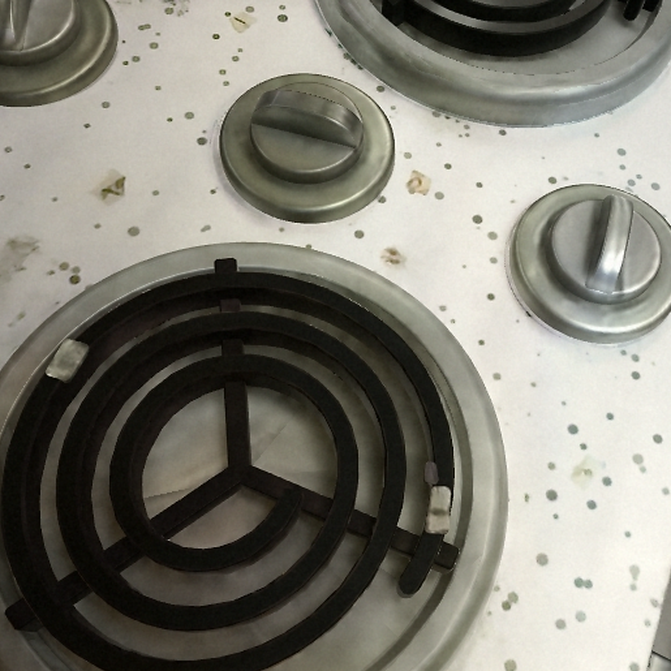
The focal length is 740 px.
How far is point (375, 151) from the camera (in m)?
0.23
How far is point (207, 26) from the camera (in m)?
0.24
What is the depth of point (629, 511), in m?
0.20
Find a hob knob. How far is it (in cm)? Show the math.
Pixel: (610, 229)
Edge pixels: (568, 207), (638, 296)
Size in the image = √((638 − 568)² + (296 − 207)²) = 113 px
Actual size ≈ 3.4 cm
Distance from the camera = focal length × actual size / size in the image = 740 × 3.4 / 113 = 22.3 cm
